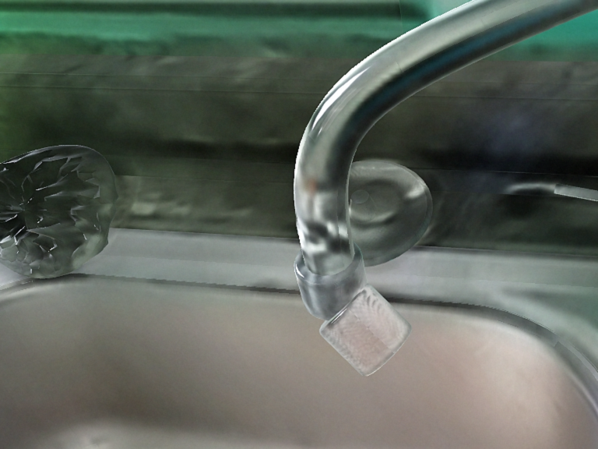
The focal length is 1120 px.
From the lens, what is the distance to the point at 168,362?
677 mm

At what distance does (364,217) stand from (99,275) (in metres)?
0.155

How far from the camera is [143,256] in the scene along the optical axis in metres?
0.647

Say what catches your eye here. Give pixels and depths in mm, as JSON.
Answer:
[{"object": "steel tap", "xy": [318, 167], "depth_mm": 385}]

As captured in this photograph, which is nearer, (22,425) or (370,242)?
(370,242)

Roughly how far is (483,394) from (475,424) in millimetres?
29

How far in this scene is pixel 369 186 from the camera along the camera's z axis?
64.3cm

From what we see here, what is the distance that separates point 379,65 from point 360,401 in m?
0.323

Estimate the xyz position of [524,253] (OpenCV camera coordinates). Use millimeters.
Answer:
(119, 15, 595)

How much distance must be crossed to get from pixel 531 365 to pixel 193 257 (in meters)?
0.197

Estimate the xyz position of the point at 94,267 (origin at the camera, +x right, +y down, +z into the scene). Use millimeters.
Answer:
(-118, 25, 648)

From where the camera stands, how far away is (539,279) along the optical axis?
23.01 inches

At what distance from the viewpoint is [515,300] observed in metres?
0.578

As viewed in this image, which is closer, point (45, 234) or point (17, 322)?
point (45, 234)

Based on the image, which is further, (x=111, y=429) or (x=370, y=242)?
(x=111, y=429)

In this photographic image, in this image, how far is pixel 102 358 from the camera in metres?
0.689

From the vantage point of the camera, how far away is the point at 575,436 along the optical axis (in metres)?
0.578

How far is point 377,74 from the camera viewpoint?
0.370 m
